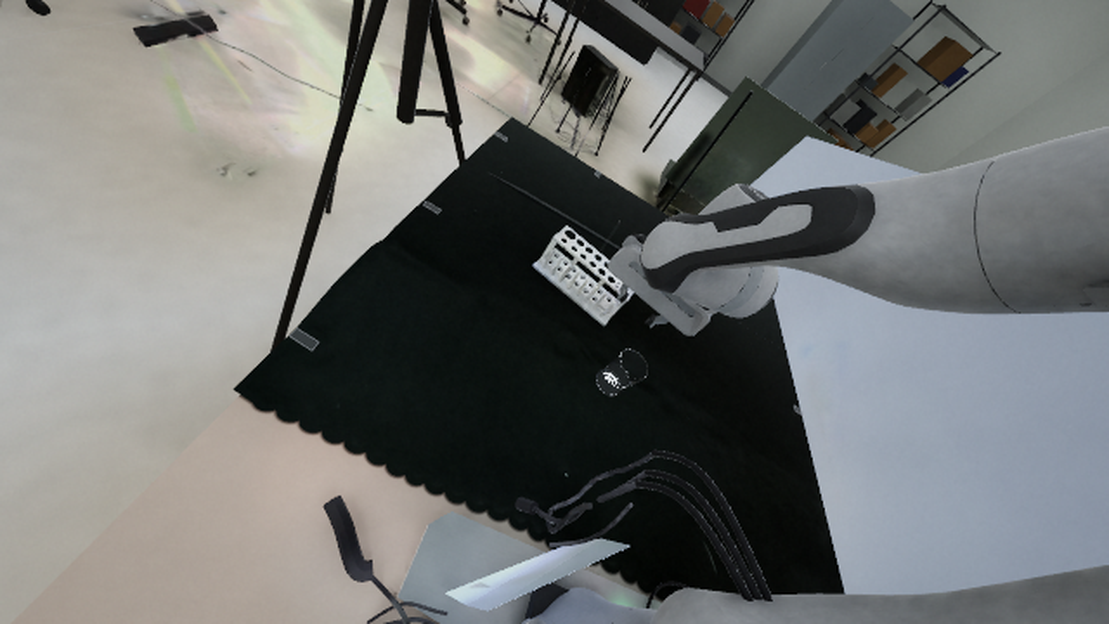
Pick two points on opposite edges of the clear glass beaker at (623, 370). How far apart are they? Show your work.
Real size: about 11.5 cm
Edge pixels: (598, 387), (644, 357)
Size in the image = sqrt((644 - 598)^2 + (387 - 357)^2) = 55 px
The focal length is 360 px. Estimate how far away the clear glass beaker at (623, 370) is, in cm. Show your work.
Distance = focal length * real size / size in the image = 360 * 11.5 / 55 = 75.3 cm
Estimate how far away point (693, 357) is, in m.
0.97
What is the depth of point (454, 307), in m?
0.73
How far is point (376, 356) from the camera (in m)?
0.61
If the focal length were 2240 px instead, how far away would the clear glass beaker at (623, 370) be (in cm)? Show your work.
Distance = focal length * real size / size in the image = 2240 * 11.5 / 55 = 468.4 cm
